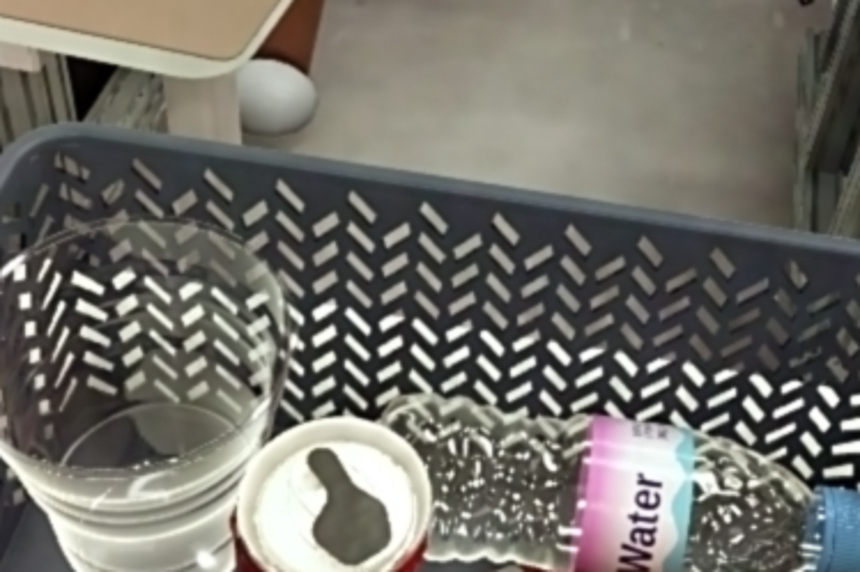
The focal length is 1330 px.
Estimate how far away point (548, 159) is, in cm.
187.2
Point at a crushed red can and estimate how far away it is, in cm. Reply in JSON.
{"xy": [348, 547], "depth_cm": 34.9}
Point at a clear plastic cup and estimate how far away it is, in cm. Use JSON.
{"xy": [139, 414], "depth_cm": 45.0}
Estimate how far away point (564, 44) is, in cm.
206.6
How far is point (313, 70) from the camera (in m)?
1.960
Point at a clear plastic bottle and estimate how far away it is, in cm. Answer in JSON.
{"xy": [520, 504], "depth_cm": 42.0}
